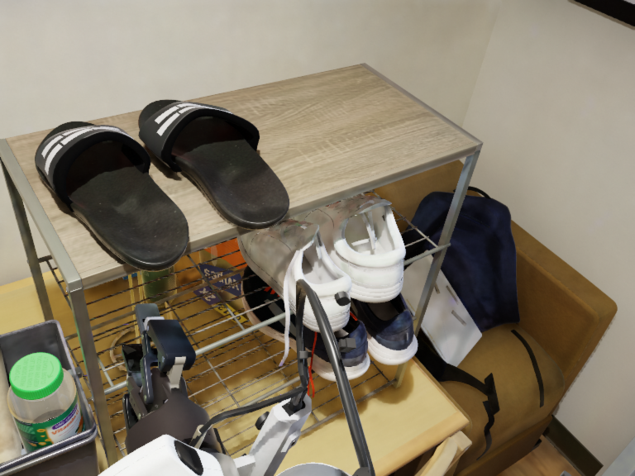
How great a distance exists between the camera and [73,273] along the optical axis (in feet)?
2.030

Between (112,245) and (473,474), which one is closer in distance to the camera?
(112,245)

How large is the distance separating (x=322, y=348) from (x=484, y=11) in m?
1.252

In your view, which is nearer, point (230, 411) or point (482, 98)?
point (230, 411)

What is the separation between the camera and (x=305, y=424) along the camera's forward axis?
123.2cm

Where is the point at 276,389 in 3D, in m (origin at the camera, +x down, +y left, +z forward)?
(0.257, 0.069, 1.018)

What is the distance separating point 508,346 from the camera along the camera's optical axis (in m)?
1.838

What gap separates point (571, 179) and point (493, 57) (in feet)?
1.496

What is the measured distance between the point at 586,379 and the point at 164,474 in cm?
182.3

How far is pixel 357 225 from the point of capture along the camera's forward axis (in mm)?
1046

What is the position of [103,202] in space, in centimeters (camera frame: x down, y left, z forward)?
(-4.1, 24.3, 68.3)

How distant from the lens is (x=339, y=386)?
0.336 m

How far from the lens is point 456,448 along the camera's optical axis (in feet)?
3.683

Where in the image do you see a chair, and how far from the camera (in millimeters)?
(444, 455), 1103 millimeters

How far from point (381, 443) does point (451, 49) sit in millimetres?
1177

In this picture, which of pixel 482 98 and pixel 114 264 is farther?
pixel 482 98

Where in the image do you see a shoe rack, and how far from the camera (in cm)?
(376,119), 93.6 cm

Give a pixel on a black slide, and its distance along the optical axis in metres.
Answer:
(191, 127), 0.821 metres

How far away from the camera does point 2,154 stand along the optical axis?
0.759m

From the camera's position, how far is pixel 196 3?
1.272m
